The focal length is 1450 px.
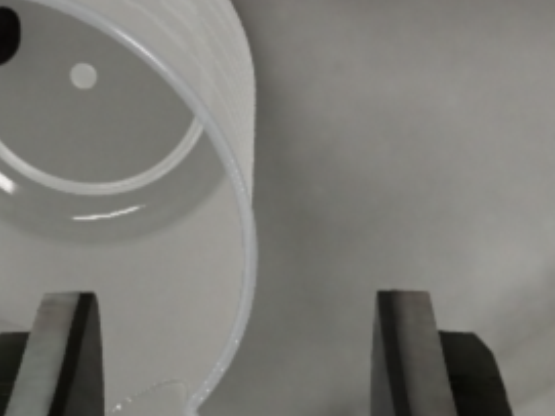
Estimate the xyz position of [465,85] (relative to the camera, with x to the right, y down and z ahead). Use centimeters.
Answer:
(3.7, -2.4, 28.5)

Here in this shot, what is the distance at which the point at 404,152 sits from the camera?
291 mm

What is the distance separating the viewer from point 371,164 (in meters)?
0.293

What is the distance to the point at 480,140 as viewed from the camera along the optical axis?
28.9cm

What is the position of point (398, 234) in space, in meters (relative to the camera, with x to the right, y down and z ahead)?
(0.025, 0.006, 0.298)

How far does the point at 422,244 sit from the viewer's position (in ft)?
0.980

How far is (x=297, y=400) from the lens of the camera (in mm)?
315

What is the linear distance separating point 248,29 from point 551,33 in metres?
0.058

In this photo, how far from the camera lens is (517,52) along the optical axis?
281mm

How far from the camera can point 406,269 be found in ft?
0.988

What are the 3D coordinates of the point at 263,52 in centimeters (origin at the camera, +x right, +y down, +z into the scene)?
(-0.3, -3.0, 28.5)

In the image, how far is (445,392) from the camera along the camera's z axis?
0.517ft

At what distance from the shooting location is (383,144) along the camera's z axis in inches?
11.44

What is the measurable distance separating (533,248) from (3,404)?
0.159 meters
